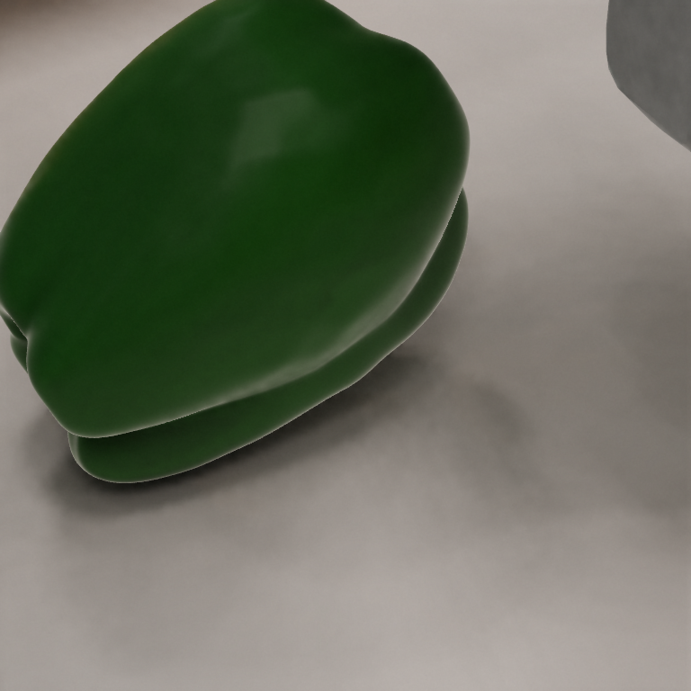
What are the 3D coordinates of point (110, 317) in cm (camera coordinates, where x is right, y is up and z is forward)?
(-4.9, 0.6, 58.0)

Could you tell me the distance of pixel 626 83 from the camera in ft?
1.67

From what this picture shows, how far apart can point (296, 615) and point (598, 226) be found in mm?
160

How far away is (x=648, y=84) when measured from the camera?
19.73 inches

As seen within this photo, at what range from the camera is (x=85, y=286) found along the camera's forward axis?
22.99 inches

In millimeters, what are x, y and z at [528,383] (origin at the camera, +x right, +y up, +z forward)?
(43, -9, 647)

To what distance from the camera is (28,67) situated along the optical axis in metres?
0.78

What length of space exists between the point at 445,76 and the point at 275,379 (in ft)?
0.60

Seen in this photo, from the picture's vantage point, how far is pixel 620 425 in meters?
0.63

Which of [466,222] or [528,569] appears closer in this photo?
[528,569]

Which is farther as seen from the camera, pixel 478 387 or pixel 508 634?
pixel 478 387

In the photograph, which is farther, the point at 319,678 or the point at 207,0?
the point at 207,0

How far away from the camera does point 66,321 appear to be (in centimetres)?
58.3

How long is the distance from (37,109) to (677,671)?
27.8cm

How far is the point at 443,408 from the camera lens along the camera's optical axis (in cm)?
64.2

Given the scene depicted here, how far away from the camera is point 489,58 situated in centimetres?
76.7

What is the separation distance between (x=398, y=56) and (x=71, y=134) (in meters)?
0.07

